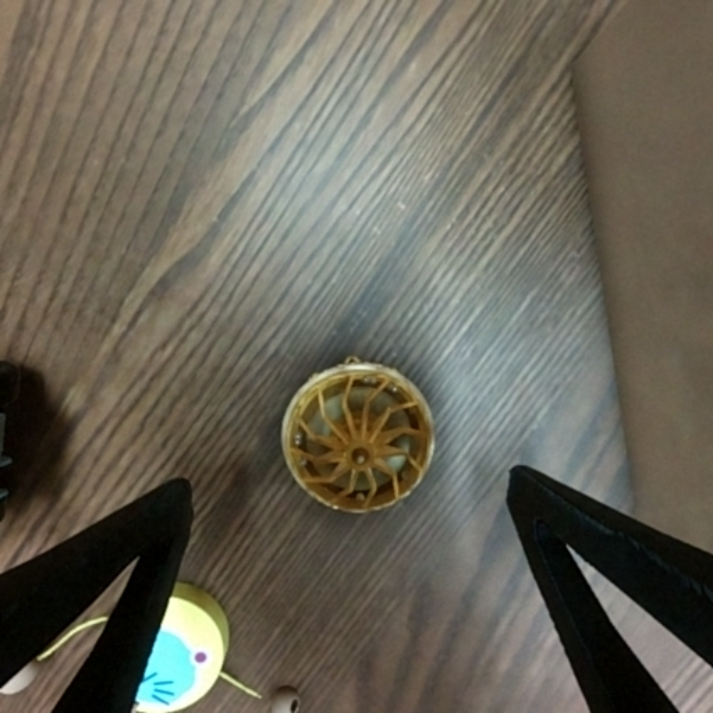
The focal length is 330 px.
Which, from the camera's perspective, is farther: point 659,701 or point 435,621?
point 435,621

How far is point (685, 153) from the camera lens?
0.284 ft

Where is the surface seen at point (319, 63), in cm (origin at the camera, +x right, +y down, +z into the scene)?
(-1.3, -10.5, 11.7)

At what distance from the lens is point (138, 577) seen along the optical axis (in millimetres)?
76

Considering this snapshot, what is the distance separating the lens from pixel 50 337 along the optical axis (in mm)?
127

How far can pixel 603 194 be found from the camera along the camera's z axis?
0.12 meters

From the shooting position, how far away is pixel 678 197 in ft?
0.30

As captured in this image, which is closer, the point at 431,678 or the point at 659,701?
the point at 659,701

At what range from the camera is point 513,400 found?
5.17 inches

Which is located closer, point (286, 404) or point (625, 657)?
point (625, 657)

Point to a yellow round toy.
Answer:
(365, 424)

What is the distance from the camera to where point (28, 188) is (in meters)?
0.12

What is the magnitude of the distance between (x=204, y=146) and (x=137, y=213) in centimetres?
3.5

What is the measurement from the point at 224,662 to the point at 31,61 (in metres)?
0.25

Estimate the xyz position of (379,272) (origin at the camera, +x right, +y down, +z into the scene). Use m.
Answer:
(0.009, -0.032, 0.125)

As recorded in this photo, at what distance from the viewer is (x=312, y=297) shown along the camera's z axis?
0.13 meters

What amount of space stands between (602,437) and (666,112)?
0.11 metres

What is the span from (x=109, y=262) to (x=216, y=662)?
164 mm
